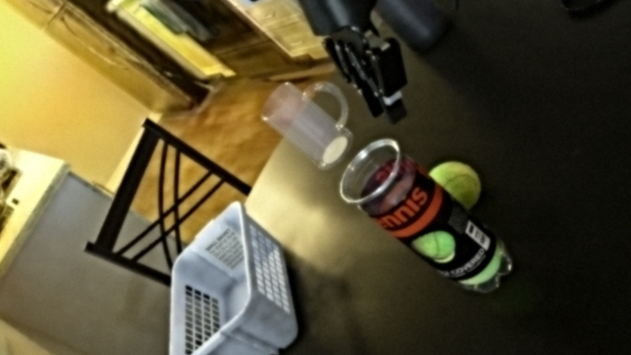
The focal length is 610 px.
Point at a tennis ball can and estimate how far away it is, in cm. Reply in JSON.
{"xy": [415, 222], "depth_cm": 61.4}
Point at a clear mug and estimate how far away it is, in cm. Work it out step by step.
Pixel: (294, 105)
Edge pixels: (279, 86), (351, 147)
Size in pixels = √((351 - 279)² + (147 - 86)²) = 94 px
Physical size ≈ 16.7 cm
Depth = focal length · physical size / size in pixels = 610 · 16.7 / 94 = 108.4 cm
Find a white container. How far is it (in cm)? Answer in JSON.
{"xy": [213, 265], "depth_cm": 114.7}
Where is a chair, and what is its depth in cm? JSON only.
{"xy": [110, 232], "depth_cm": 163.3}
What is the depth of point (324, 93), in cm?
128.4
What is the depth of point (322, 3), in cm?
60.2
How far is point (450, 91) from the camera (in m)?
0.946
